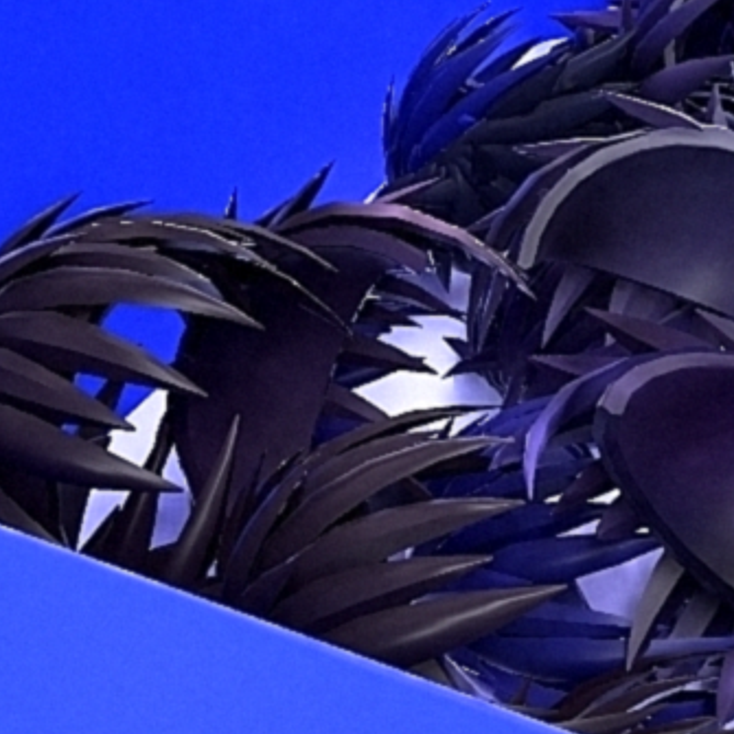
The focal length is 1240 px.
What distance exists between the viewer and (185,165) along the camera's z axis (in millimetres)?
225

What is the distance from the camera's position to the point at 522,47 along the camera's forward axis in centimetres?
26.8

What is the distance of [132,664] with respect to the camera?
0.062 metres

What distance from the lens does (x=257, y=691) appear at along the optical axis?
60 millimetres

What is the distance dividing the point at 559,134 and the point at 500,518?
82mm

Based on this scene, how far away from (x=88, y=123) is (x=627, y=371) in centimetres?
10.2

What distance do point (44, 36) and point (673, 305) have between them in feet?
0.341

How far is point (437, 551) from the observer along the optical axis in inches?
6.66

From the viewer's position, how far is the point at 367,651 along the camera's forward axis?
0.119 metres

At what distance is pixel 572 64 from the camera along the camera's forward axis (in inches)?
8.54

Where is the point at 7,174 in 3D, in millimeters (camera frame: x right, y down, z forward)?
(-55, -29, 190)

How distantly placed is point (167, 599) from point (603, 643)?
0.098 meters

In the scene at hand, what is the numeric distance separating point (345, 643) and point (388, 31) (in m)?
0.184

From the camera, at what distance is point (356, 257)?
17.3 centimetres

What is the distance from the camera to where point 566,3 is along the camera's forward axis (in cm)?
33.5

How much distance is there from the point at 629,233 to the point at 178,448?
0.074m

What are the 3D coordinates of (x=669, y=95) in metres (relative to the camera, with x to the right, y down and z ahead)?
(0.048, -0.042, 0.209)

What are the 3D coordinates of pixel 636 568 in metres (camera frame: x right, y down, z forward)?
(0.039, 0.029, 0.180)
